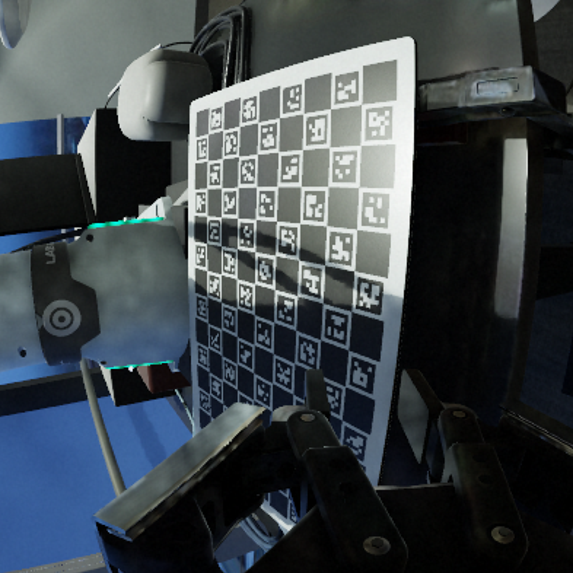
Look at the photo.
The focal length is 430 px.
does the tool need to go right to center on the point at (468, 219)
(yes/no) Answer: Yes.
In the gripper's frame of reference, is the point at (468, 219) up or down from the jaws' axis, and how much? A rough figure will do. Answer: Up by 7 cm.
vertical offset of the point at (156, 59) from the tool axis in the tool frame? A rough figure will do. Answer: Up by 23 cm.
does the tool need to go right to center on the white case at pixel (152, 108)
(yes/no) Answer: No.
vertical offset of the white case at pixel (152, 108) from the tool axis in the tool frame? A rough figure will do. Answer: Up by 17 cm.
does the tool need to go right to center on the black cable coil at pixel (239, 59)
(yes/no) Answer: No.
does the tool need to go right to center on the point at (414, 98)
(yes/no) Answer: Yes.
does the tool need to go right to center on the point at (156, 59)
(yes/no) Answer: No.
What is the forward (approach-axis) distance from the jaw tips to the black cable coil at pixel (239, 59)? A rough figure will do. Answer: 27 cm.
